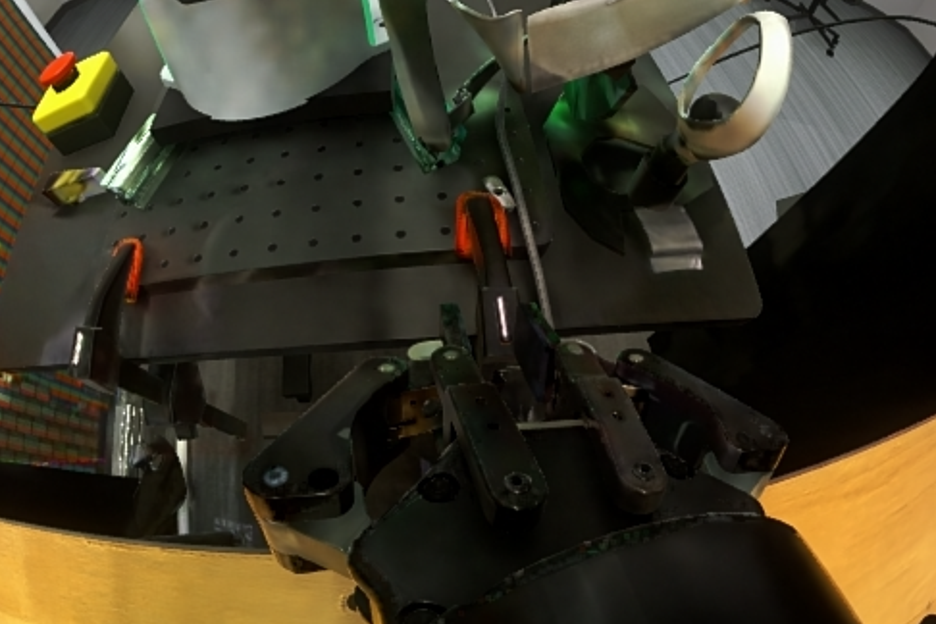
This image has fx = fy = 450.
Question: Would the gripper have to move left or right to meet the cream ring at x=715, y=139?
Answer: right

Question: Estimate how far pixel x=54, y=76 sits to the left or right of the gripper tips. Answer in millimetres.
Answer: 335 mm to the left

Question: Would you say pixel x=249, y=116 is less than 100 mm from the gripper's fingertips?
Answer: nope

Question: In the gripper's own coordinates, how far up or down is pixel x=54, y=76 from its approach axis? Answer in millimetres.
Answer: 167 mm up

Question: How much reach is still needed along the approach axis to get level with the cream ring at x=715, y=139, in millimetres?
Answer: 32 mm

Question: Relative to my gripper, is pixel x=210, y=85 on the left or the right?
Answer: left

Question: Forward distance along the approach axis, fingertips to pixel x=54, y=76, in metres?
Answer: 0.194 m

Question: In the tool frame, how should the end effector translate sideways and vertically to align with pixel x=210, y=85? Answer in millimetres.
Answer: 147 mm to the left, 112 mm up

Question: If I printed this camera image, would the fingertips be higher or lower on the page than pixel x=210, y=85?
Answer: lower

